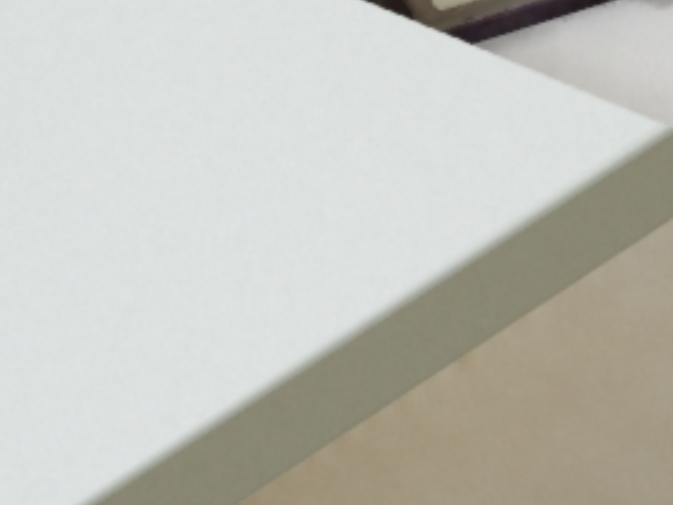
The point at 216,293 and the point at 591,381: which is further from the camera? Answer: The point at 591,381
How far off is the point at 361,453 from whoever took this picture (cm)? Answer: ~95 centimeters
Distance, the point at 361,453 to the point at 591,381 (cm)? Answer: ~6 centimeters
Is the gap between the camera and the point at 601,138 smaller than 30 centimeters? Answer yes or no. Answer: No
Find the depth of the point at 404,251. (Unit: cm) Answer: ~60 centimeters
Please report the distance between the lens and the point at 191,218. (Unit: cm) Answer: ~63 centimeters
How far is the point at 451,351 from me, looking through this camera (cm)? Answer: ~60 centimeters
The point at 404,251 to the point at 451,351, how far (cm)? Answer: ~2 centimeters
